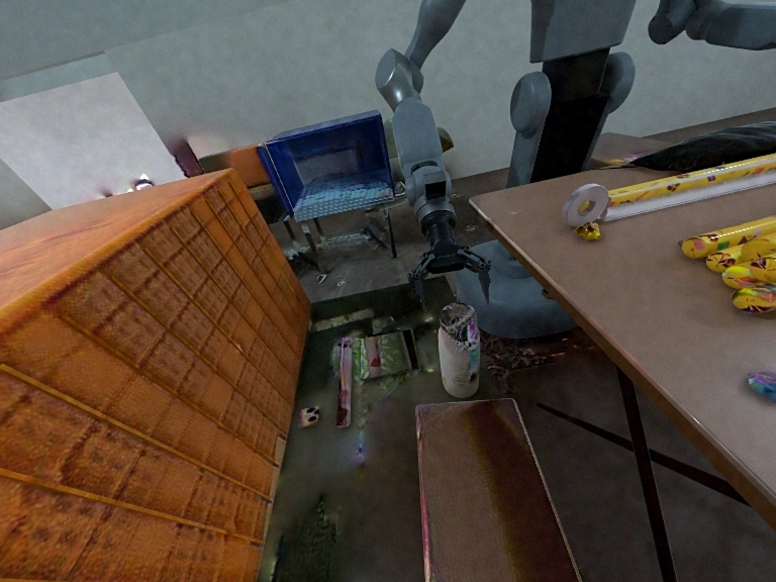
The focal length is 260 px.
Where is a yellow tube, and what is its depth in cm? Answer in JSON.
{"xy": [760, 303], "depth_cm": 26.0}
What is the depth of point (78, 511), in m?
0.208
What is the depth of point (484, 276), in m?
0.448
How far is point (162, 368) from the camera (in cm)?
30.0
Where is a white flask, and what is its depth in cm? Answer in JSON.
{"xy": [466, 361], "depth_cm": 43.5}
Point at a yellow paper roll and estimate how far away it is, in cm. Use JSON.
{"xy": [668, 185], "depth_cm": 46.8}
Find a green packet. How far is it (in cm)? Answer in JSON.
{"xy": [374, 357], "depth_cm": 61.3}
